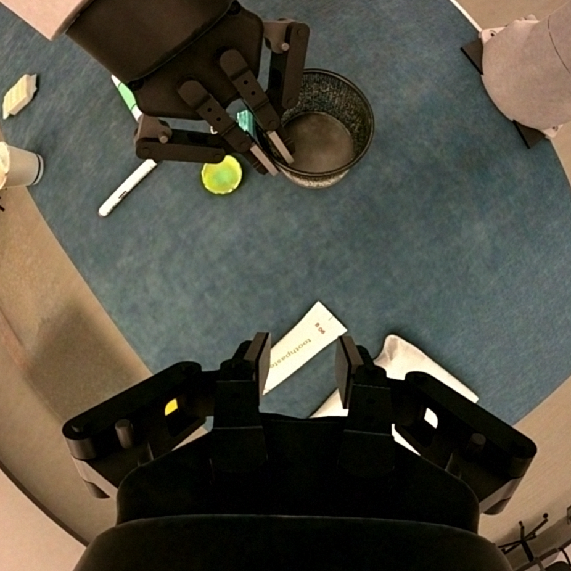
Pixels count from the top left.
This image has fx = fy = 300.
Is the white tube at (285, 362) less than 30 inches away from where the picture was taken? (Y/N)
Y
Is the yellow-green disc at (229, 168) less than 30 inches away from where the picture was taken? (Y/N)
Y
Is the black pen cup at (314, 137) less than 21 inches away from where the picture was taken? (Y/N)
Y
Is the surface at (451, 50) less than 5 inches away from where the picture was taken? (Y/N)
N
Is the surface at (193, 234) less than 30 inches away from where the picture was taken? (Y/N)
Y
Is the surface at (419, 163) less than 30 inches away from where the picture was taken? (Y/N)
Y
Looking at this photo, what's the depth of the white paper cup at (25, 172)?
around 12.9 inches
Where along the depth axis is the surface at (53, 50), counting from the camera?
around 12.2 inches
